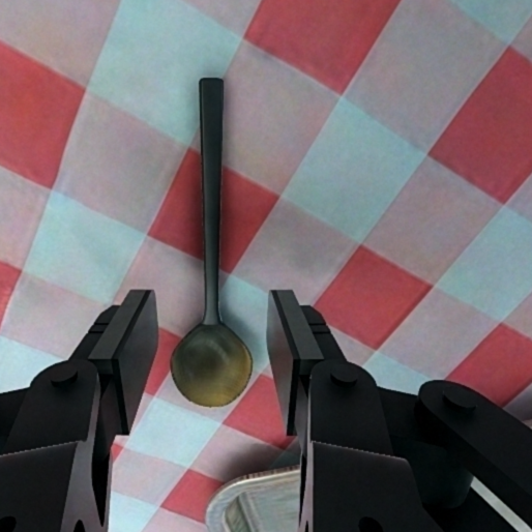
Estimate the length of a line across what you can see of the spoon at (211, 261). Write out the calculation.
Real span ≈ 13.7 cm
Edges: (211, 77), (211, 408)
Span in pixels = 408 − 77 = 331 px
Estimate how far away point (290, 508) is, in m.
0.206
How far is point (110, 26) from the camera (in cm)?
11.4
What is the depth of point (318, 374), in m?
0.066
